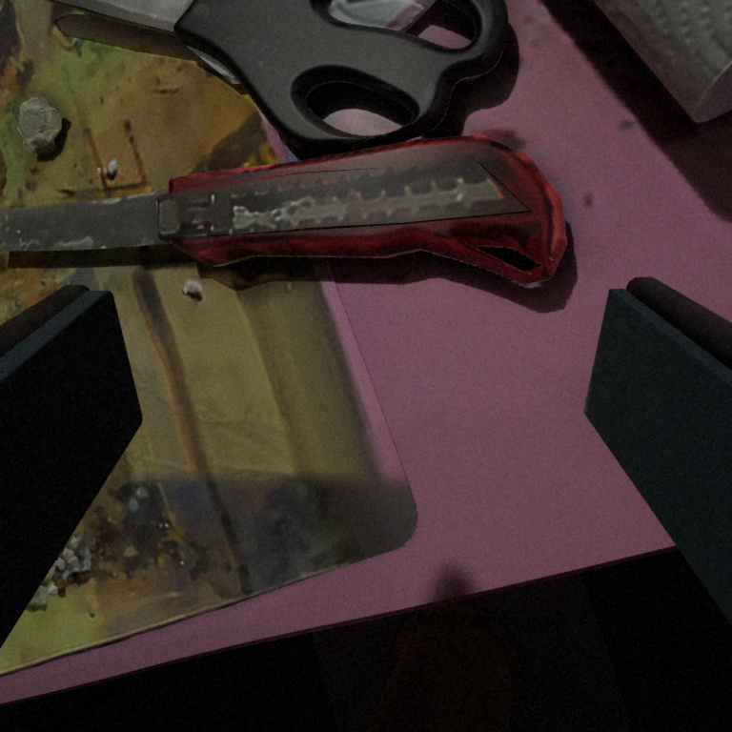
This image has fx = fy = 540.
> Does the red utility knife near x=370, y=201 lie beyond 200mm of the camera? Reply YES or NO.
NO
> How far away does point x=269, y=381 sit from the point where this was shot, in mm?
193mm
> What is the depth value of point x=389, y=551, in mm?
178mm
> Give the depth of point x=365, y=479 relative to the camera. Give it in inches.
7in
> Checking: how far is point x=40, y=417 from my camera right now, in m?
0.06m
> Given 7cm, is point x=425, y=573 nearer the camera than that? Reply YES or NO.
NO
